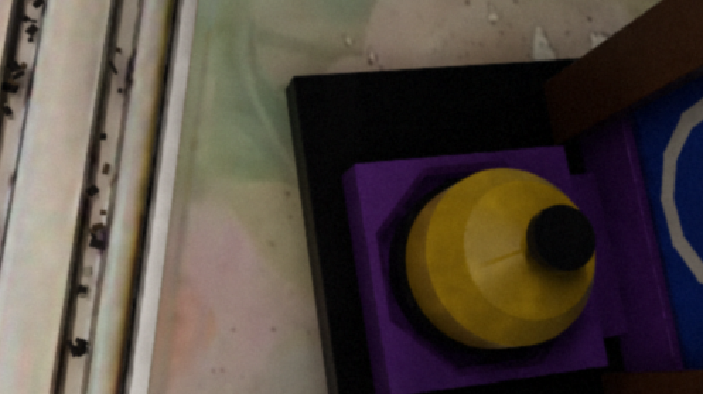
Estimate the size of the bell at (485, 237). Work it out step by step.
True span ≈ 4.7 cm
Endpoints: (465, 177), (522, 348)
Span in pixels = sqrt((522 - 465)^2 + (348 - 177)^2) = 180 px
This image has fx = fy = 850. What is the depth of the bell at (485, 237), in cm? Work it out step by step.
Distance from the camera = focal length * true span / span in pixels = 850 * 4.7 / 180 = 22.2 cm
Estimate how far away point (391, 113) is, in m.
0.262
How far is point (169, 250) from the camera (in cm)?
25.5
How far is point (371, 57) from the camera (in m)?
0.279
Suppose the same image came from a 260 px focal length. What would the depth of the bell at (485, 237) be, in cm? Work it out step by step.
Distance from the camera = focal length * true span / span in pixels = 260 * 4.7 / 180 = 6.8 cm
